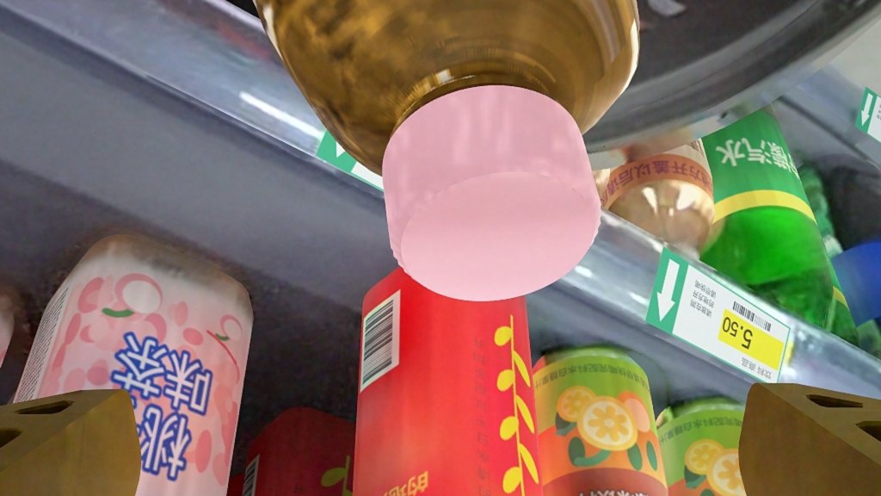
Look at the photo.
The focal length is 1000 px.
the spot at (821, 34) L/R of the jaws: right
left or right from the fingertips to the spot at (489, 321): right
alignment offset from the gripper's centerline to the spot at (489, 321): right: 21 millimetres, then down: 146 millimetres
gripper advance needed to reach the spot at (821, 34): 399 millimetres
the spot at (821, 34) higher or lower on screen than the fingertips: higher
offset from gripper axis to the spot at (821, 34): right: 197 millimetres, then down: 55 millimetres
